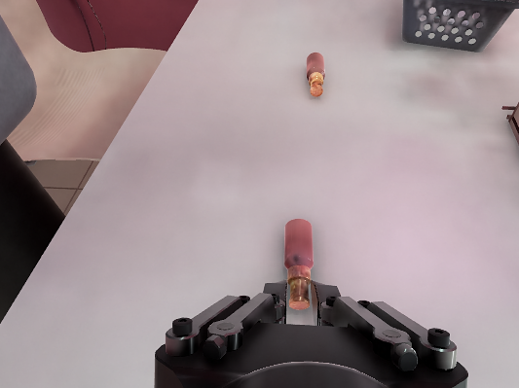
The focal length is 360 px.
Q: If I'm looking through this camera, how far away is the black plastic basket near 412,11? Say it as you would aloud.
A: Thirty-nine centimetres.
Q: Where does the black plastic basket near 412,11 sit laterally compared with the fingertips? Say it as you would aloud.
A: Right by thirteen centimetres.
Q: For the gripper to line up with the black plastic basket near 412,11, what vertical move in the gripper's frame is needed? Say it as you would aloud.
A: Up by twenty-four centimetres.
